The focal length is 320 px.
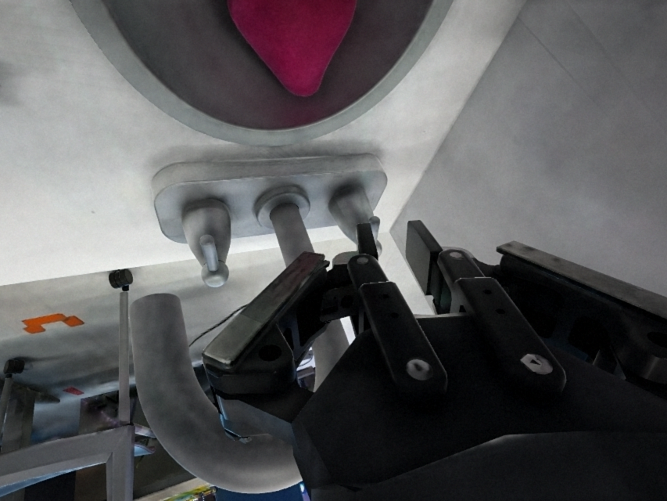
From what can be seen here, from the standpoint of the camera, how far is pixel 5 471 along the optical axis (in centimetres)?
62.1

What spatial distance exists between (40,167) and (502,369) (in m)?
0.22

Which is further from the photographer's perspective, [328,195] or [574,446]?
[328,195]

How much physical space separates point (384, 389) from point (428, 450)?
0.051ft

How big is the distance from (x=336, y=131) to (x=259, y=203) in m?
0.07

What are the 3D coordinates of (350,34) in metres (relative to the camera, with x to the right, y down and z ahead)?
(0.009, -0.126, 0.190)

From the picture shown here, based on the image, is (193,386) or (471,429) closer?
(471,429)

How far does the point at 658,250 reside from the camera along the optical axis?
145 millimetres

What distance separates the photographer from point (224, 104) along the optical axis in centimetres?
17.4

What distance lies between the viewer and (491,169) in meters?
0.21

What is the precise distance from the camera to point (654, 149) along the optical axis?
142 mm

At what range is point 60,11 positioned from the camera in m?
0.11

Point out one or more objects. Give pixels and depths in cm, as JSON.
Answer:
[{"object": "faucet handle", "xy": [207, 230], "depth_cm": 18.0}]

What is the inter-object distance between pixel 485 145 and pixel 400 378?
0.617 feet

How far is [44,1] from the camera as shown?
109 mm

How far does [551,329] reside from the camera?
0.12 meters

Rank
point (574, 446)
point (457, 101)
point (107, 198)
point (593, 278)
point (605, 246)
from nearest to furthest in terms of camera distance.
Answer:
point (574, 446)
point (593, 278)
point (605, 246)
point (107, 198)
point (457, 101)

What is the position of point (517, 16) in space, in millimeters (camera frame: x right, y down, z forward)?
(99, -127, 184)
